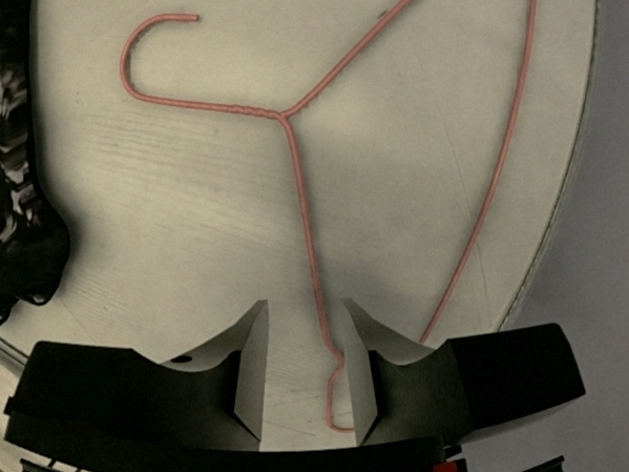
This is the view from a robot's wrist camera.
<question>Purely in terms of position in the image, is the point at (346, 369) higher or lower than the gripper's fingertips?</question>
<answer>In the image, the point at (346, 369) appears lower than the gripper's fingertips.</answer>
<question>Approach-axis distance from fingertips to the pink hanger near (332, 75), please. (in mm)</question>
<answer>That'd be 80 millimeters.</answer>
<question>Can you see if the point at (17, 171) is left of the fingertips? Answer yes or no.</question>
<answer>Yes</answer>
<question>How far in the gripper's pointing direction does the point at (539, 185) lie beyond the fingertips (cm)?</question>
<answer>5.1 centimeters forward.</answer>
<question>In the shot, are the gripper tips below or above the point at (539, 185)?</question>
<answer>The gripper tips appear below the point at (539, 185) in the shot.</answer>
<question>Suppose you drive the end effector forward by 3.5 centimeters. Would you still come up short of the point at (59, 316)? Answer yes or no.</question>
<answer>No</answer>
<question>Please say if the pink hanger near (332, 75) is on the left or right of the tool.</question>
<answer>Confirmed: right.</answer>
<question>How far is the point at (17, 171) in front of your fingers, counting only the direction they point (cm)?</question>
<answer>4.5 centimeters or so.</answer>
